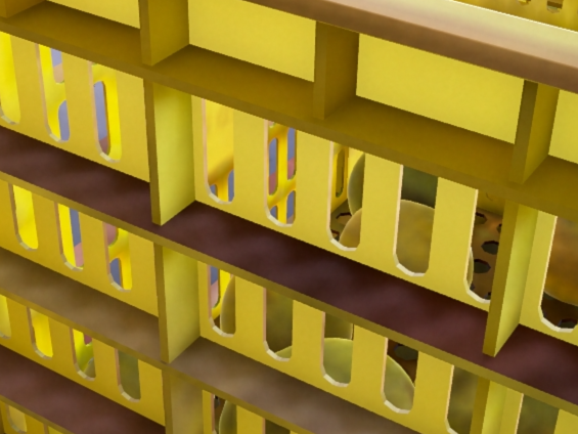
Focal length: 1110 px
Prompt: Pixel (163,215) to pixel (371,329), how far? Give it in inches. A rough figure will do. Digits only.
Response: 2

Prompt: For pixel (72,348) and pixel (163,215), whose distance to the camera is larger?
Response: pixel (72,348)

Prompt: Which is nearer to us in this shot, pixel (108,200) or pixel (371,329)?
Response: pixel (371,329)

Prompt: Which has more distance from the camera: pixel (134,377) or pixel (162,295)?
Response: pixel (134,377)

